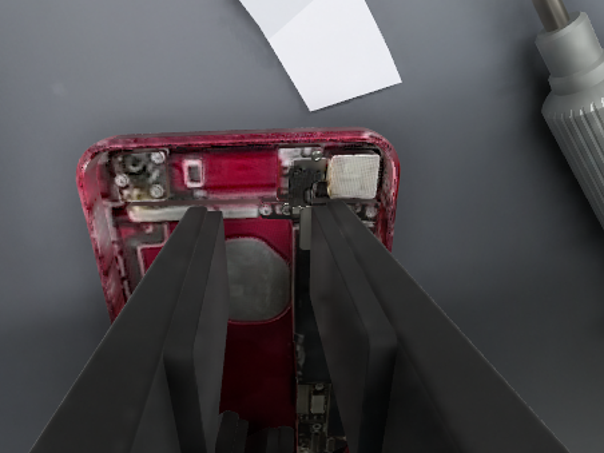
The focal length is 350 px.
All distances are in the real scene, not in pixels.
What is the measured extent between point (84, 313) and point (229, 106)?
6.4 cm

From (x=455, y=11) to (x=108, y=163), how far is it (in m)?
0.075

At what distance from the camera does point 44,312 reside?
0.085 m

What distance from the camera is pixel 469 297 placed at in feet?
0.327

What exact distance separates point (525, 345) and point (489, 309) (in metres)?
0.019

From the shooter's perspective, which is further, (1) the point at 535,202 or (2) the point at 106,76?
(1) the point at 535,202

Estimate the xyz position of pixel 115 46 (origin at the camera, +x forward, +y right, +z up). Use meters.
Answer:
(0.064, -0.036, 0.034)

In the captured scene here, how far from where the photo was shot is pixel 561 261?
98 millimetres

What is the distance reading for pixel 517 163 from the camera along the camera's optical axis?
8.5 cm

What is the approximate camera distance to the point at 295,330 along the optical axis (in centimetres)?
9.0

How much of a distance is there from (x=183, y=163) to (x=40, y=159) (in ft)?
0.101

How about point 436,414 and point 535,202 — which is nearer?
point 436,414

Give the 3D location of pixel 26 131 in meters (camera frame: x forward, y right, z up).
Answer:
(0.068, -0.057, 0.020)

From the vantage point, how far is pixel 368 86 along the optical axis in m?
0.071

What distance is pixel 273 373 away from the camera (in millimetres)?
100

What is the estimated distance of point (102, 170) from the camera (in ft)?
0.233

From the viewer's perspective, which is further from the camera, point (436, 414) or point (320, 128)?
point (320, 128)
